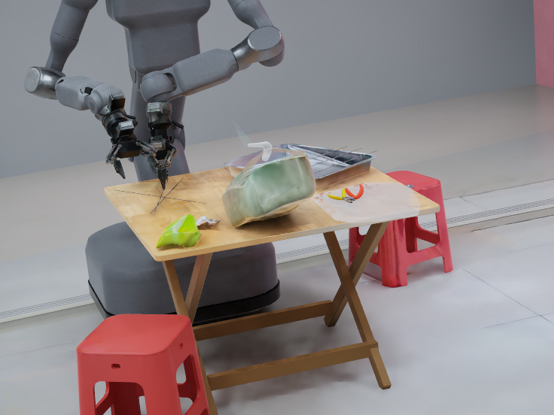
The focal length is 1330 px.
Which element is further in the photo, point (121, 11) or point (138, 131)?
point (138, 131)

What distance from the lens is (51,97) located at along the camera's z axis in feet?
13.138

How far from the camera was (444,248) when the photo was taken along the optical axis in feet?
15.090

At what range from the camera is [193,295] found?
144.80 inches

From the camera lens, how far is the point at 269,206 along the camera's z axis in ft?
10.923

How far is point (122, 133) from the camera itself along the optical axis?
11.985 ft

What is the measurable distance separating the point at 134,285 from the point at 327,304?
605 millimetres

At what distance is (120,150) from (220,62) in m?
0.456

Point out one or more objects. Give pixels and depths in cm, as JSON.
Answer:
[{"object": "green packet", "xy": [185, 237], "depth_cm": 335.5}]

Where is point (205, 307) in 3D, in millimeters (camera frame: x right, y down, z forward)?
(-226, 317, 4216)

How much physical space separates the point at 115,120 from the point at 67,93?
0.250 metres

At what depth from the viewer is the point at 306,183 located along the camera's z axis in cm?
338.3

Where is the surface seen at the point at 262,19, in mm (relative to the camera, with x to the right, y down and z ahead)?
(-44, -565, 3994)

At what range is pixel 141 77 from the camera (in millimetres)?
4088

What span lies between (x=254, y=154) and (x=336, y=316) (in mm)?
569

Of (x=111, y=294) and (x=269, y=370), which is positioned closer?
(x=269, y=370)

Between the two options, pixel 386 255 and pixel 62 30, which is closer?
pixel 62 30

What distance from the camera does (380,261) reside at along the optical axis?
4.543 meters
